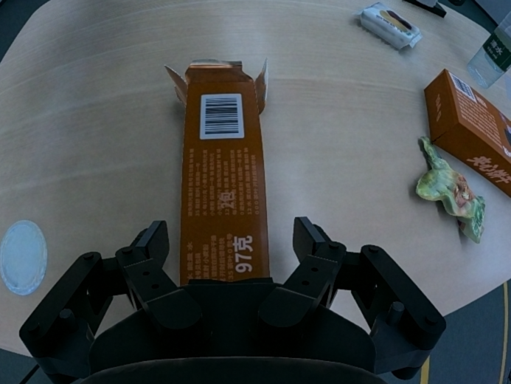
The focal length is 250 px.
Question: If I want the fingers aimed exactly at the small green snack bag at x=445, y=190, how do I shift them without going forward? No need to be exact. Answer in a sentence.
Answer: The move is 8 inches right and 1 inch up.

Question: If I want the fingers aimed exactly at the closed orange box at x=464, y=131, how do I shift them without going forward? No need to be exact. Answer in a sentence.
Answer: The move is 10 inches right and 3 inches up.

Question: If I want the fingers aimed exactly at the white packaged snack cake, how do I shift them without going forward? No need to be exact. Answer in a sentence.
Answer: The move is 9 inches right and 9 inches up.

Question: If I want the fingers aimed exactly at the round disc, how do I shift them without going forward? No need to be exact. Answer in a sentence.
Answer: The move is 8 inches left and 2 inches down.

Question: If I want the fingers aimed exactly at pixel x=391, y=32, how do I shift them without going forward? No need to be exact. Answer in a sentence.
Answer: The move is 9 inches right and 9 inches up.

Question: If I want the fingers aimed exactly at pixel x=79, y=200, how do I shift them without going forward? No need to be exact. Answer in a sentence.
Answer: The move is 5 inches left and 0 inches up.

